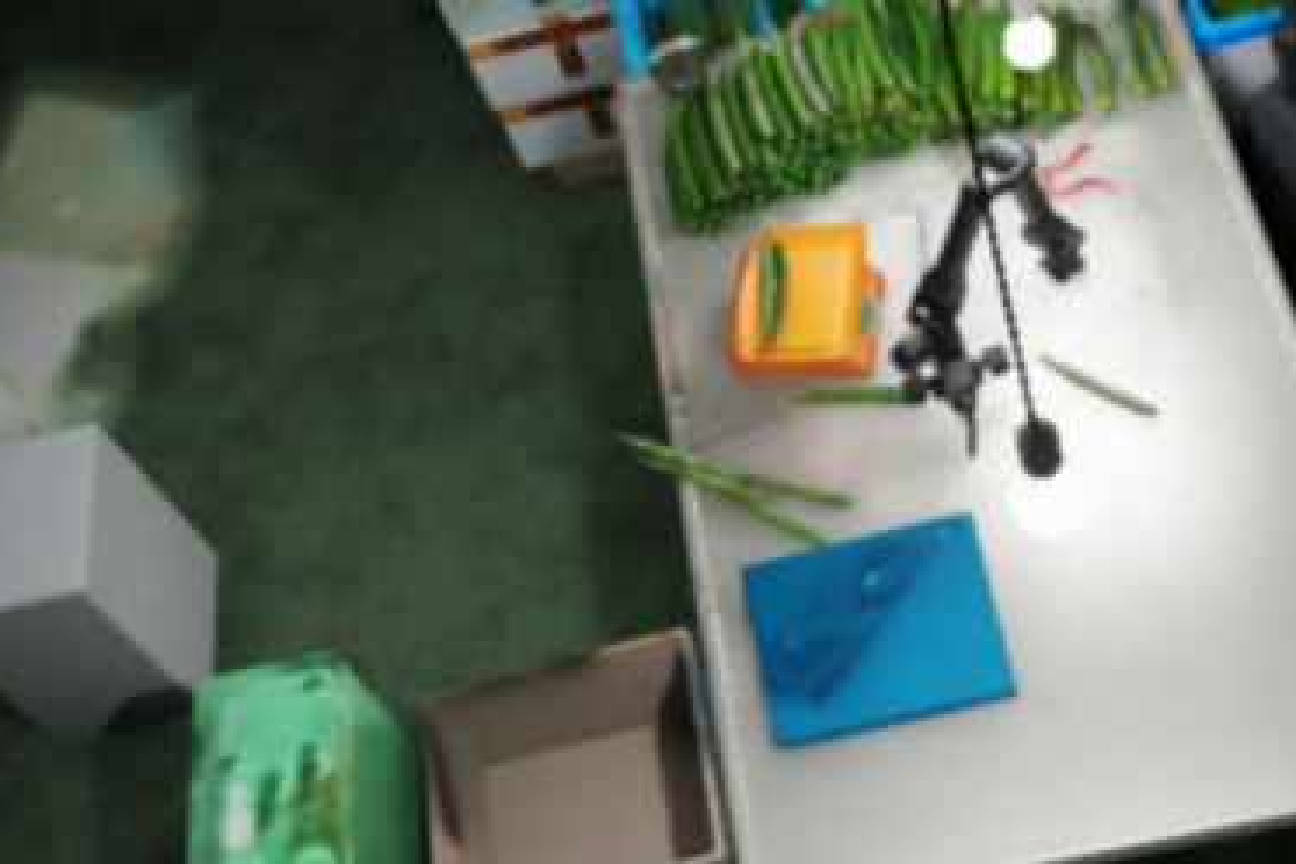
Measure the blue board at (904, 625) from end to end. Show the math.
Real size ≈ 40.3 cm
Opposite edges: (760, 662), (995, 603)
Size in the image = √((995 − 760)² + (662 − 603)²) = 242 px
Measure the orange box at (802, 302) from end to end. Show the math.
Real size ≈ 28.1 cm
Opposite edges: (731, 304), (884, 300)
Size in the image = √((884 − 731)² + (304 − 300)²) = 153 px
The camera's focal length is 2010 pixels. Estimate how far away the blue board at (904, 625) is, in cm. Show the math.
Distance = focal length × real size ÷ size in the image = 2010 × 40.3 ÷ 242 = 334.7 cm
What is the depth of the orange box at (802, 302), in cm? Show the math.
Distance = focal length × real size ÷ size in the image = 2010 × 28.1 ÷ 153 = 369.2 cm
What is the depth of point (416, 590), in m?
4.678
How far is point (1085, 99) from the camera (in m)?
3.803
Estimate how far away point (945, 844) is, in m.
3.168
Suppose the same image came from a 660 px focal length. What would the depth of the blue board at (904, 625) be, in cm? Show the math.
Distance = focal length × real size ÷ size in the image = 660 × 40.3 ÷ 242 = 109.9 cm
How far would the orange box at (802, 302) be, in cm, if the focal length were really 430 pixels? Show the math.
Distance = focal length × real size ÷ size in the image = 430 × 28.1 ÷ 153 = 79.0 cm
